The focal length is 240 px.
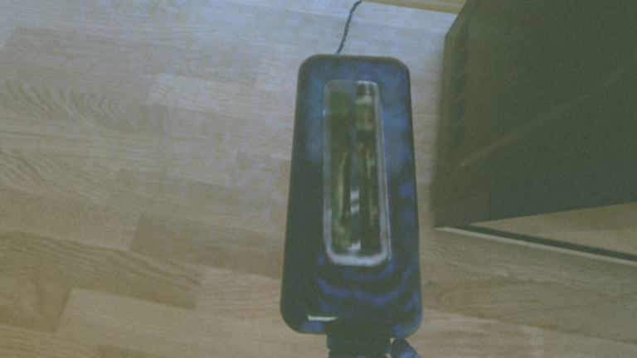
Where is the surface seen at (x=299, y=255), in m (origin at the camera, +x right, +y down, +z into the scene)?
(-0.012, 0.048, 0.152)

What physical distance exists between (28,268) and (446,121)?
550mm

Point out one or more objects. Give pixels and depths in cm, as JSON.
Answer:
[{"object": "black toaster", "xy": [330, 287], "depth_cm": 14.7}]

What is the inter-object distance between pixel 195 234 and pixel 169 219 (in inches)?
1.61

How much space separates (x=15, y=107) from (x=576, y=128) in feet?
2.075

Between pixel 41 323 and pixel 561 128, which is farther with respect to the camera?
pixel 41 323

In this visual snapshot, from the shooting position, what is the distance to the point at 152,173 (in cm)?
32.9

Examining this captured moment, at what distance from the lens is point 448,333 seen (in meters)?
0.281

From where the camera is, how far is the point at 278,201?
320 mm

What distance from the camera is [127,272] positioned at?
0.297 m

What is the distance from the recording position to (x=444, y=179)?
0.288m

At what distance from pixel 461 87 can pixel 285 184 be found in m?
0.248

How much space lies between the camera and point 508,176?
185mm

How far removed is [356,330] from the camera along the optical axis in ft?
0.468

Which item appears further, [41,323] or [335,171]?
[41,323]

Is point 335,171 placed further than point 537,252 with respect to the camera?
No

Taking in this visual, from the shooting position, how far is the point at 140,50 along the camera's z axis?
380mm

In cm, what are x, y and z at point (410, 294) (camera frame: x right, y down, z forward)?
(5.5, 7.0, 14.6)
